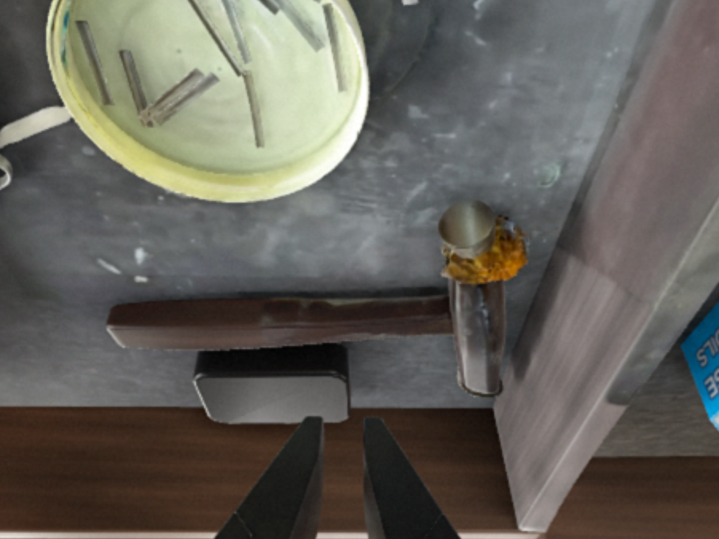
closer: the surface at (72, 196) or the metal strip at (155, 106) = metal strip at (155, 106)
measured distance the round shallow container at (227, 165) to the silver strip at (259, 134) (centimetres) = 2
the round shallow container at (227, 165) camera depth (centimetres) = 25
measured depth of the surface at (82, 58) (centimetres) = 21
